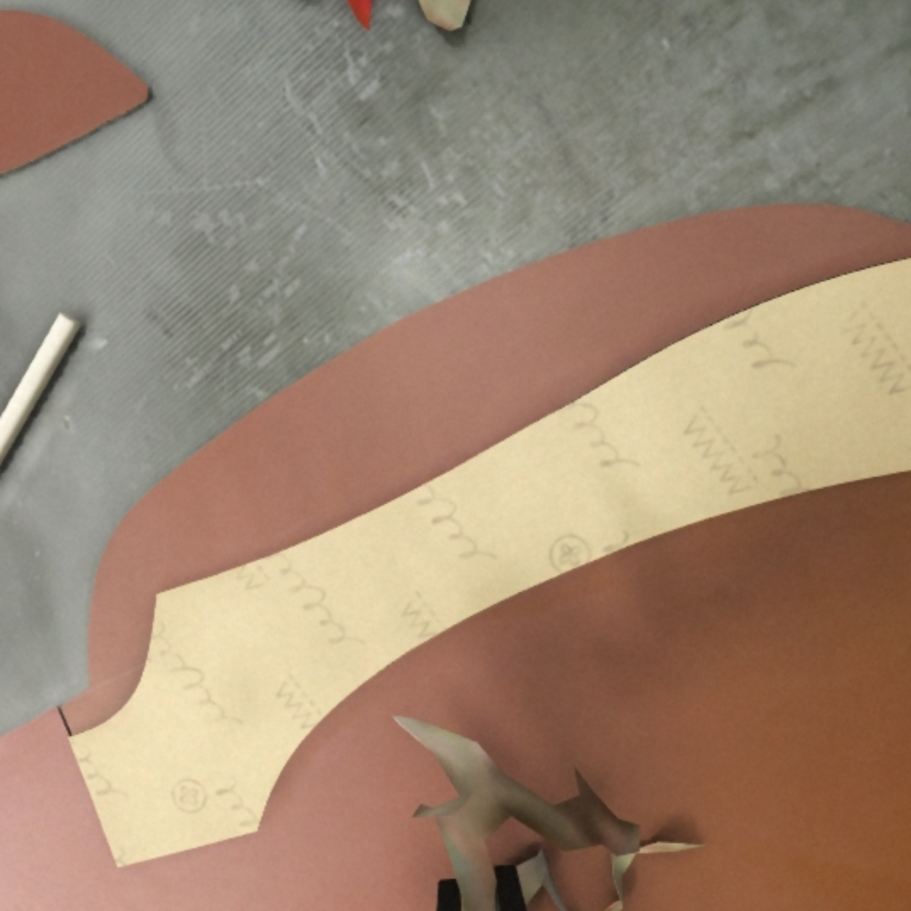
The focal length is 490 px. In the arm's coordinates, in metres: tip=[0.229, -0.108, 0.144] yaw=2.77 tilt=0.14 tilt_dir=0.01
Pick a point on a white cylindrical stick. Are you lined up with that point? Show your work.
White cylindrical stick: at (31, 384)
Where the gripper would land: (484, 786)
Offset right in the image ~ -0.193 m
Offset up in the image ~ 0.184 m
Image right, in the arm's axes = (cos(yaw), sin(yaw)) = (cos(2.77), sin(2.77)) = (-0.932, 0.363)
Image up, in the arm's axes = (-sin(yaw), cos(yaw)) = (-0.363, -0.932)
Move = offset right * image right + offset up * image up = -0.193 * (-0.932, 0.363) + 0.184 * (-0.363, -0.932) = (0.113, -0.242) m
Goal = tip + move = (0.229, -0.108) + (0.113, -0.242) = (0.342, -0.350) m
Length of the move = sqrt(0.113**2 + (-0.242)**2) = 0.267 m
Lined up (within 0.02 m)? 0.267 >= 0.02, so no
